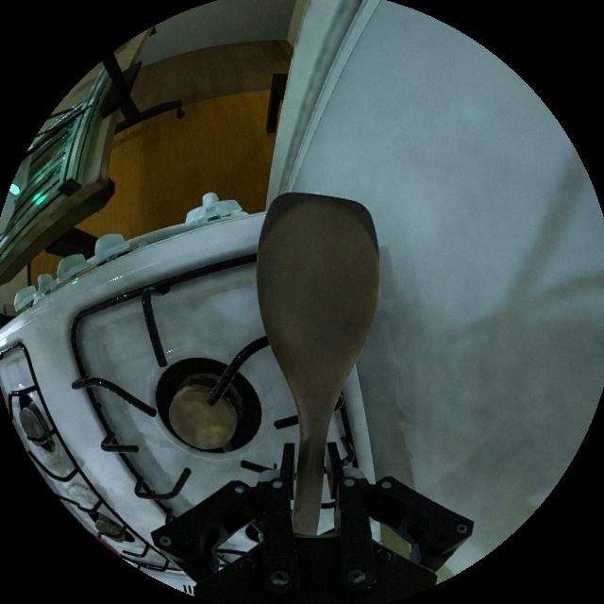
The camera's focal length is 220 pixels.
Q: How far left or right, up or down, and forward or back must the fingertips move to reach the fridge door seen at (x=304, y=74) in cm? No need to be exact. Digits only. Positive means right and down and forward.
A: +0, -35, +2
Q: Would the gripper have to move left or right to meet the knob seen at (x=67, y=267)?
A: left
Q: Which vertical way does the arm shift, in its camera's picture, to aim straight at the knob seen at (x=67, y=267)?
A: up
